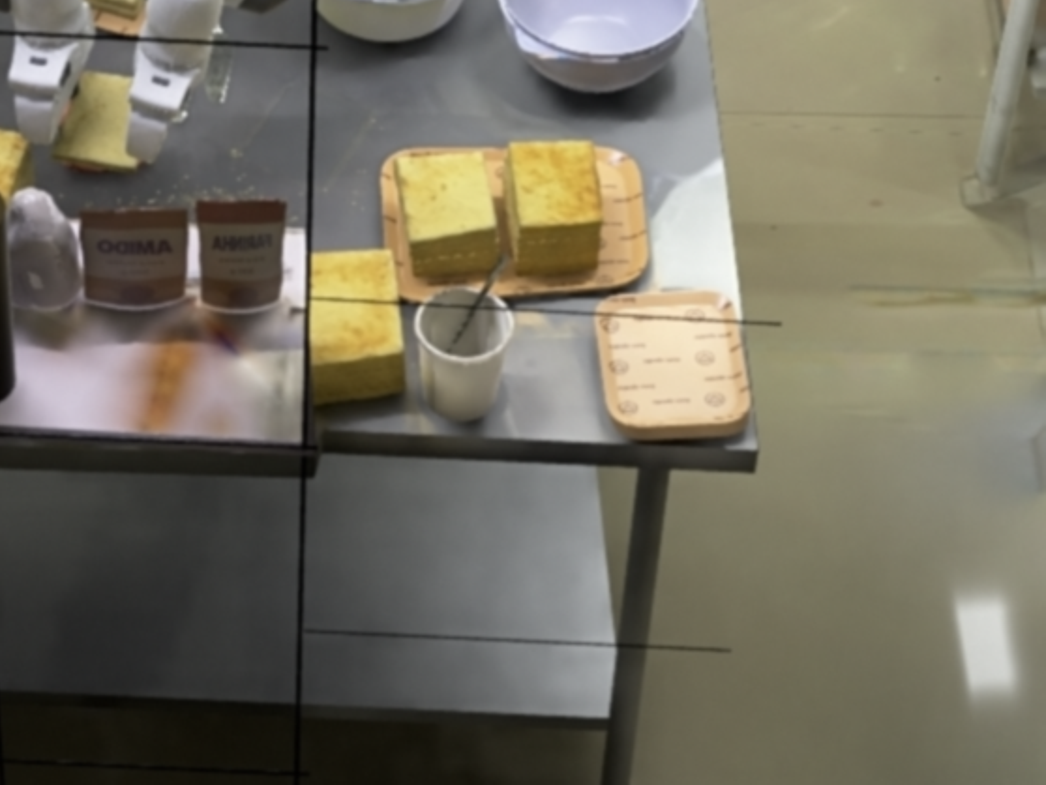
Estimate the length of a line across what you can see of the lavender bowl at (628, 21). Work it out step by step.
Physical size: about 25.7 cm
Opposite edges: (500, 4), (696, 4)
Size in pixels = 696 - 500 = 196 px
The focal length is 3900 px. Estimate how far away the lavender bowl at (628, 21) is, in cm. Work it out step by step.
Distance = focal length * physical size / size in pixels = 3900 * 25.7 / 196 = 511.4 cm
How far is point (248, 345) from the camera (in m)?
4.41
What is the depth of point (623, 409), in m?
4.66
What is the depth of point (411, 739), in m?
5.35
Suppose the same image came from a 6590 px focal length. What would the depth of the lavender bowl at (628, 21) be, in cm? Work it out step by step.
Distance = focal length * physical size / size in pixels = 6590 * 25.7 / 196 = 864.1 cm
